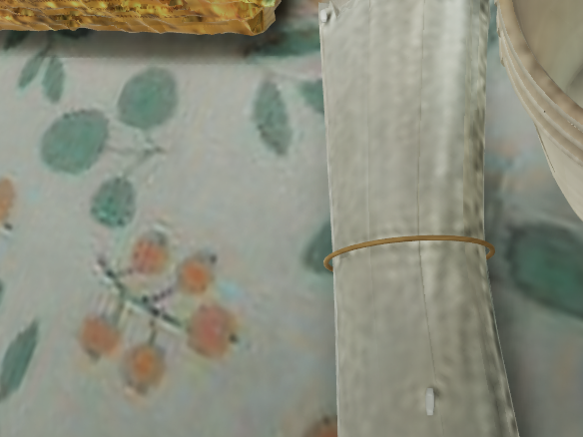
* **pixel (52,183) observed depth:** 31.3 cm
* **nearer the camera, pixel (190,229) or pixel (451,114):** pixel (451,114)
* **depth of pixel (28,257):** 30.6 cm
* **pixel (284,179) distance from lens:** 26.9 cm
